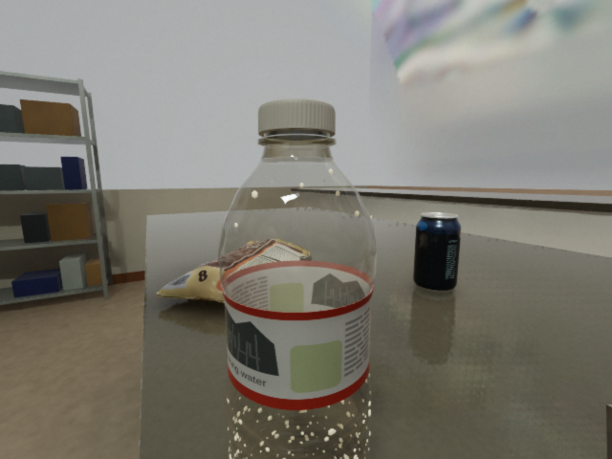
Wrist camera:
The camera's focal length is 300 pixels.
further back: the water bottle at <283, 392> or the point at <89, 427> = The point at <89, 427>
the dark blue soda can at <443, 247> distance from viewpoint = 445 mm
point-to-point distance the point at <468, 325>–the water bottle at <283, 392> = 341 mm
